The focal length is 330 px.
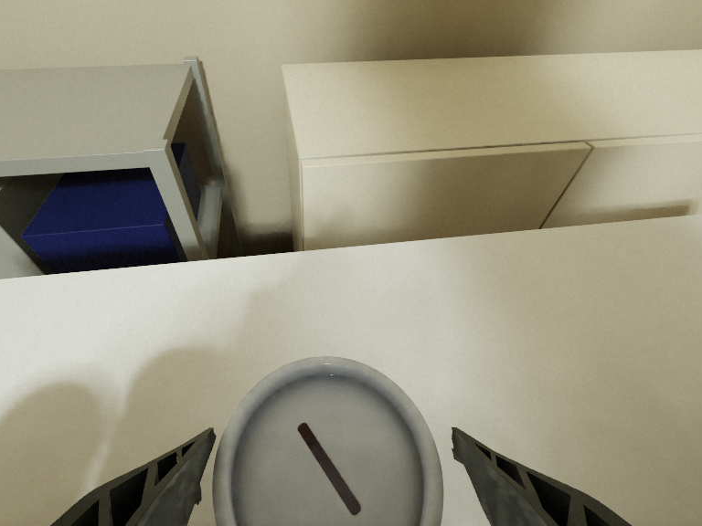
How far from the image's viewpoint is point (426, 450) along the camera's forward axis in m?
0.110

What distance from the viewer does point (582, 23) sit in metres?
0.897

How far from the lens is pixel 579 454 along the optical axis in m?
0.220

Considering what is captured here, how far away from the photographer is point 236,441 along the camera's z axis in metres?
0.109

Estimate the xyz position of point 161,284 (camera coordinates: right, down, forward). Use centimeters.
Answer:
(-17.1, 1.9, 27.7)

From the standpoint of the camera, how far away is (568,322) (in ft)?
0.949

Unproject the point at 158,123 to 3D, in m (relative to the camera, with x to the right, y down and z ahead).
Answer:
(-0.314, -0.226, 0.503)

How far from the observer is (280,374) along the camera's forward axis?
12.2cm

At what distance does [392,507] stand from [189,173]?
0.866m

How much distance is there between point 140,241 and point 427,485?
0.661 metres

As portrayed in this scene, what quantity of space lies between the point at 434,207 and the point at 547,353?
35.7 centimetres

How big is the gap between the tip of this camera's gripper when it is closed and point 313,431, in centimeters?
0.9

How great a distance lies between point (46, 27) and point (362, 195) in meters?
0.772

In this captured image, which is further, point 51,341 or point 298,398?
point 51,341

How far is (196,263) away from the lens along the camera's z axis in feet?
0.975

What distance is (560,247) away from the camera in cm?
35.4

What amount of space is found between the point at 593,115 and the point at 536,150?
19.7 cm

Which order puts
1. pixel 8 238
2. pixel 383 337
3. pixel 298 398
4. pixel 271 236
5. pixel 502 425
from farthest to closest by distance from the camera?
pixel 271 236 → pixel 8 238 → pixel 383 337 → pixel 502 425 → pixel 298 398

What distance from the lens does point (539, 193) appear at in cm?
61.3

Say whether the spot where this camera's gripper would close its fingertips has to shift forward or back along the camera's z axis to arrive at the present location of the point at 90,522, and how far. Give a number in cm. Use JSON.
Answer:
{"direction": "back", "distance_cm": 4.9}

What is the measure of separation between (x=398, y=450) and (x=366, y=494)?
1.7cm

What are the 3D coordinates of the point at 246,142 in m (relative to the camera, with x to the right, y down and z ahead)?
(-0.304, -0.342, 0.910)

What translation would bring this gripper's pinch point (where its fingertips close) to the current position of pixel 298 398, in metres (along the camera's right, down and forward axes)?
(-0.014, -0.014, 0.008)

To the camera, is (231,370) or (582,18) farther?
(582,18)

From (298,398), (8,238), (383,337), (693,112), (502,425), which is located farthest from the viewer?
(693,112)

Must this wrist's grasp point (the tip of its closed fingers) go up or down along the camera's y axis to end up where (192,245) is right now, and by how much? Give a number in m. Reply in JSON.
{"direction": "up", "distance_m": 0.098}

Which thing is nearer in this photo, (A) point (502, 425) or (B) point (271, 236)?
(A) point (502, 425)
